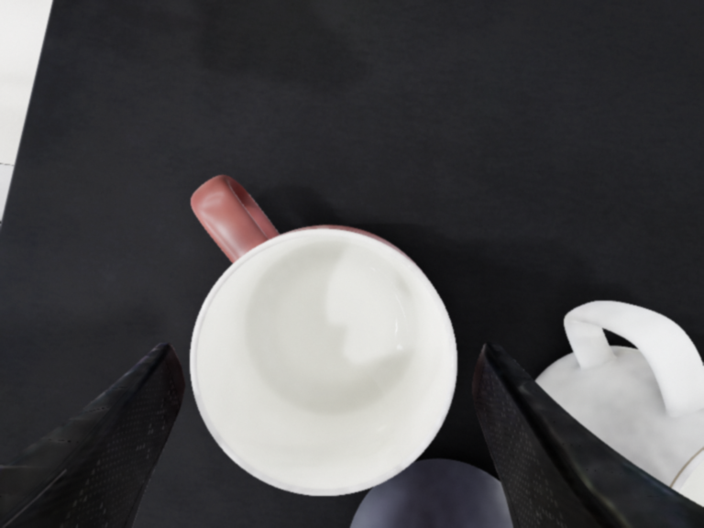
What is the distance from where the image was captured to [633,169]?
20.8 centimetres

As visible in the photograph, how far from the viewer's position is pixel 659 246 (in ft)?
0.681

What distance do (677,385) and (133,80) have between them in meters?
0.268

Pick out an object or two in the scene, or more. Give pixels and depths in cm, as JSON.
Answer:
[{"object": "red cup", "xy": [339, 319], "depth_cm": 20.1}]

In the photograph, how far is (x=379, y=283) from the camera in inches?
7.92

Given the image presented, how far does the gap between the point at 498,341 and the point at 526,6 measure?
17.5 cm

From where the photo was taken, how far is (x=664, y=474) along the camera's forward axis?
0.121 metres

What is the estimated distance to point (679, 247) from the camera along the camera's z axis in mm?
208

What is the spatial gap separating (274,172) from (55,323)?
5.39 inches

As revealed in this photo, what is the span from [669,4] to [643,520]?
0.256 metres

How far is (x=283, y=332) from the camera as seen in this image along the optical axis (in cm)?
20.0

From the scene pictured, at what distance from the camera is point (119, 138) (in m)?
0.206

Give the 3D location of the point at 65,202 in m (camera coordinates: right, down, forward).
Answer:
(-0.148, -0.032, 0.206)

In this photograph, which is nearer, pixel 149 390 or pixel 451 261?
pixel 149 390

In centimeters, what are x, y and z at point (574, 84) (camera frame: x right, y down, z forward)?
(11.6, -9.3, 20.8)

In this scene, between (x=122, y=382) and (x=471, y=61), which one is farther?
(x=471, y=61)

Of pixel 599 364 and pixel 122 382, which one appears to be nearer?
pixel 122 382

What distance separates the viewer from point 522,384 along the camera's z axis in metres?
0.109
